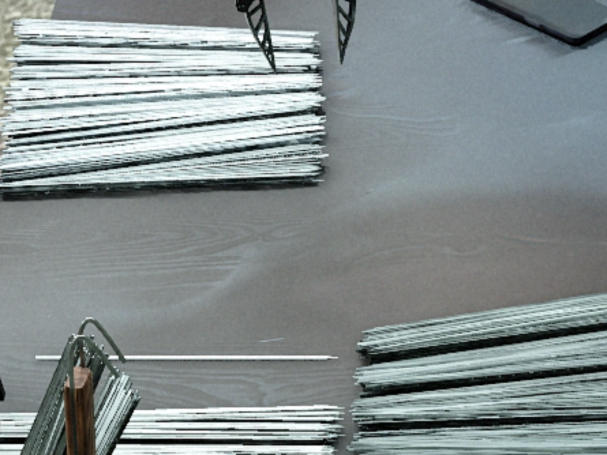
Along the viewing direction, how far away is point (561, 105) in m?
Answer:
around 2.51 m
I'd like the distance from the camera to the black flat slab at (583, 19). Answer in m.
Answer:
around 2.62 m
What depth would a depth sensor at the camera report for point (29, 195) in m?
Answer:
around 2.44 m
Distance of the black flat slab at (583, 19) relative to point (29, 195) in m?
Answer:
around 0.63 m
Estimate depth: point (97, 314). Answer in m.
Answer:
around 2.28 m
between point (374, 448) and point (254, 215) which is further from camera
Answer:
point (254, 215)
is point (343, 345) further away than 1.3 m from cam
Return a boolean.
Answer:
true
